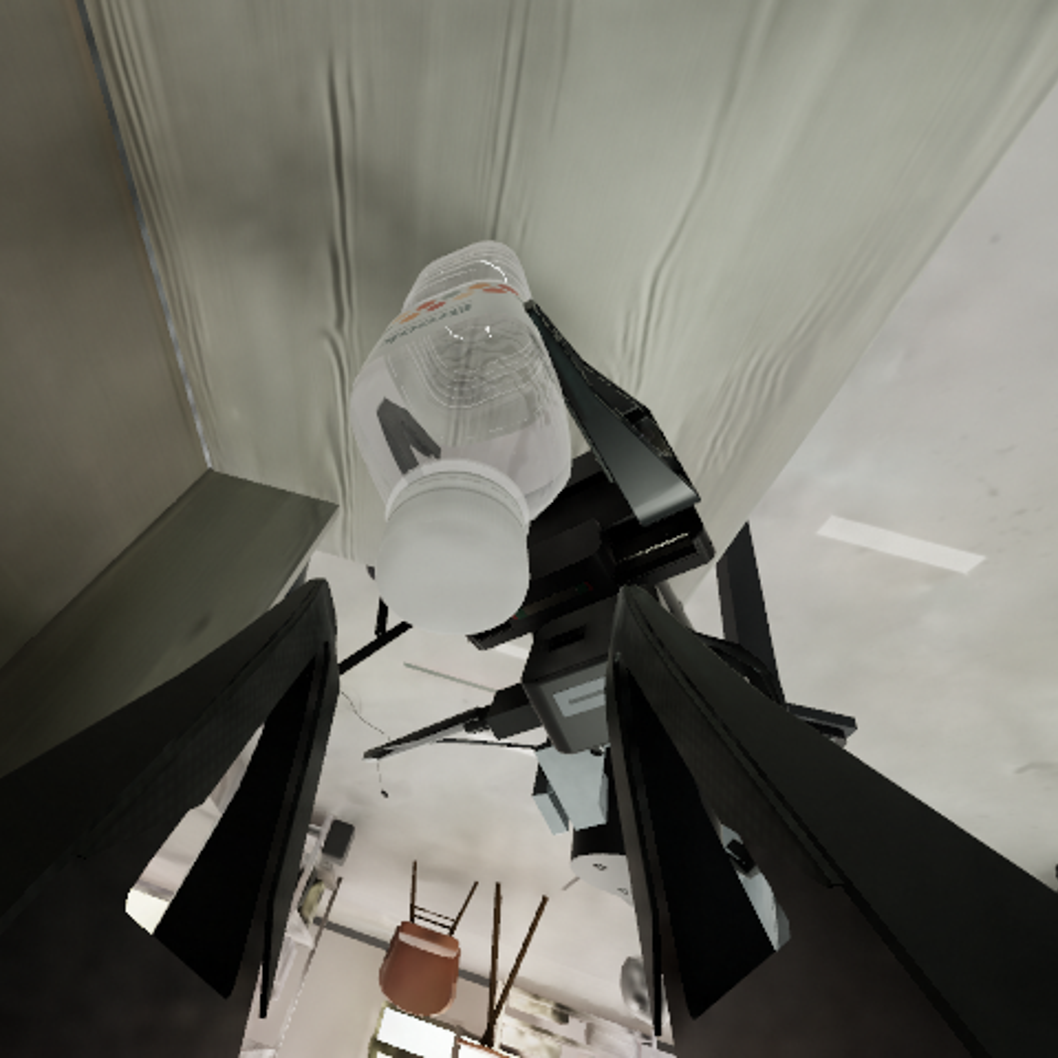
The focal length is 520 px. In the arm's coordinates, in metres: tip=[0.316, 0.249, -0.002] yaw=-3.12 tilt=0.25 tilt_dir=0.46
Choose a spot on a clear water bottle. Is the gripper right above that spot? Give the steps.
Clear water bottle: at (444, 371)
Where the gripper would land: (477, 583)
Error right in the image ≈ -0.021 m
Error up in the image ≈ 0.019 m
Image right, in the arm's axes = (cos(yaw), sin(yaw)) = (cos(-3.12), sin(-3.12)) = (-1.000, -0.022)
Image up, in the arm's axes = (-sin(yaw), cos(yaw)) = (0.022, -1.000)
Move = error right * image right + error up * image up = -0.021 * (-1.000, -0.022) + 0.019 * (0.022, -1.000) = (0.021, -0.019) m
New position = tip + move = (0.316, 0.249) + (0.021, -0.019) = (0.337, 0.230) m
Distance to move = sqrt(0.021^2 + (-0.019)^2) = 0.028 m
Lined up (within 0.02 m)? 0.028 >= 0.02, so no
